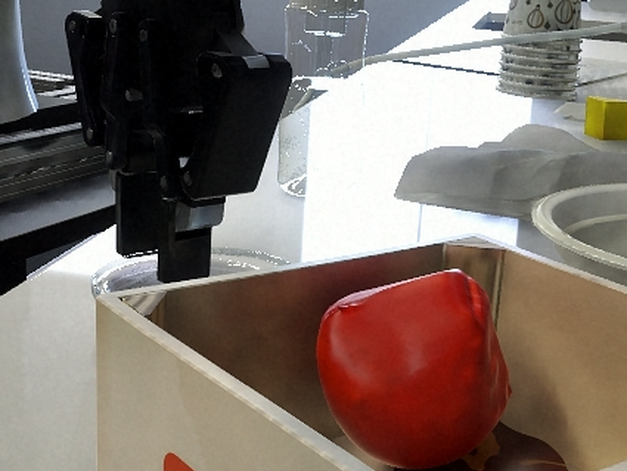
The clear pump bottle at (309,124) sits 595 mm from the camera.
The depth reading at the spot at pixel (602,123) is 845 mm.
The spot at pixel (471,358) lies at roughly 262 mm from the camera.
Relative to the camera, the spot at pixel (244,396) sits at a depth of 205 mm.
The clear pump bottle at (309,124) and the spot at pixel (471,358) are 350 mm apart.
